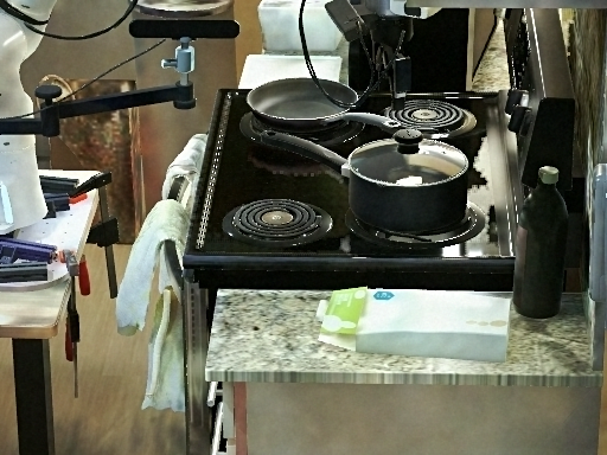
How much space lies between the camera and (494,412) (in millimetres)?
3377

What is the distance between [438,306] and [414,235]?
0.777 feet

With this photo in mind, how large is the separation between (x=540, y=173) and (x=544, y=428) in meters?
0.404

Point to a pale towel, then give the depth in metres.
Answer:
[166,215], 3.839 metres

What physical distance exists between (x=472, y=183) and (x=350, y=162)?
0.293m

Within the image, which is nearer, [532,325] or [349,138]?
[532,325]

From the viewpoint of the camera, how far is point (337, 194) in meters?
3.797

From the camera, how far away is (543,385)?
10.884 feet

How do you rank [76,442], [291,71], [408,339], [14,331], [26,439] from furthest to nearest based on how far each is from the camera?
[76,442]
[291,71]
[26,439]
[14,331]
[408,339]

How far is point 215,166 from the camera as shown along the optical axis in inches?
153.75

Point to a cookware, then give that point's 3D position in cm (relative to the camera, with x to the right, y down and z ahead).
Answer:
(433, 167), at (21.9, -10.1, 360.7)

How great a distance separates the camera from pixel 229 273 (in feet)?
11.720

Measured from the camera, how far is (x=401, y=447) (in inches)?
134.28

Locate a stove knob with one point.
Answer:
(524, 119)

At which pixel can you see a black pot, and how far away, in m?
[429, 209], 3.592 m

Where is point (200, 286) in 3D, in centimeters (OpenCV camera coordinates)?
(-17.2, 9.8, 358.5)

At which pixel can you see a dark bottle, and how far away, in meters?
(544, 239), 3.409 meters

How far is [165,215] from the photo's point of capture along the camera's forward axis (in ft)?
12.593

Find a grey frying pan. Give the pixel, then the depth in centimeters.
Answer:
(279, 107), 411.9 centimeters

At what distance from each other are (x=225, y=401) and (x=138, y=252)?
1.823 feet

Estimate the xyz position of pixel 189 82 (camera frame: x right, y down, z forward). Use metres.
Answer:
(-0.183, -0.232, 3.408)

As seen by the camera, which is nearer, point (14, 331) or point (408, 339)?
point (408, 339)

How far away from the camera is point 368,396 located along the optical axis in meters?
3.374
